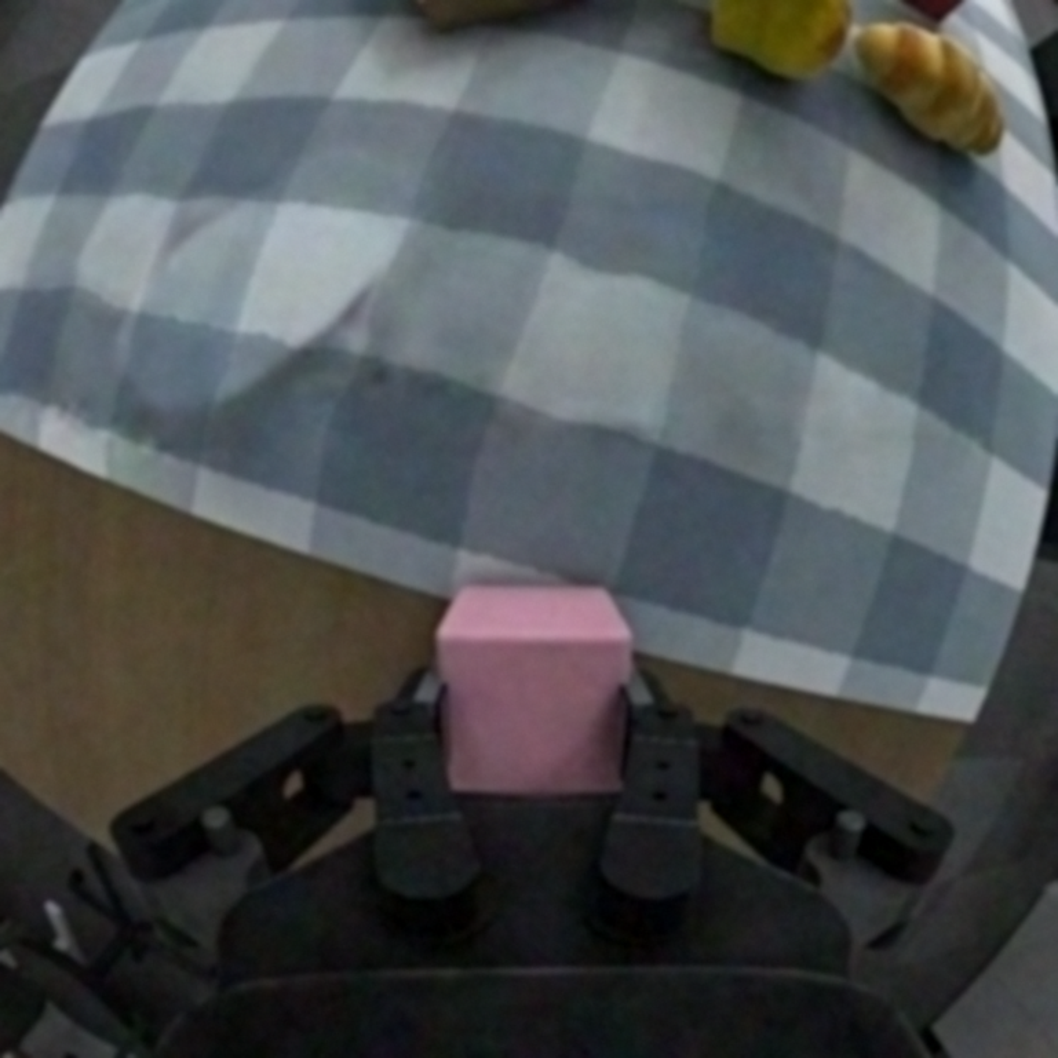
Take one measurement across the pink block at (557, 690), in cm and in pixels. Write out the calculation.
Actual size ~ 4.3 cm
Opposite edges: (449, 690), (618, 690)
Size in pixels = 618 - 449 = 169 px
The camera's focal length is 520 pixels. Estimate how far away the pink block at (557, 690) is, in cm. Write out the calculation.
Depth = focal length * actual size / size in pixels = 520 * 4.3 / 169 = 13.2 cm
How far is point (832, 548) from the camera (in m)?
0.174
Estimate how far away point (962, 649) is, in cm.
18.1
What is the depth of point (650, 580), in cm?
17.5
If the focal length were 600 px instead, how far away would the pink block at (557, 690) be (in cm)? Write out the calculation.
Depth = focal length * actual size / size in pixels = 600 * 4.3 / 169 = 15.3 cm
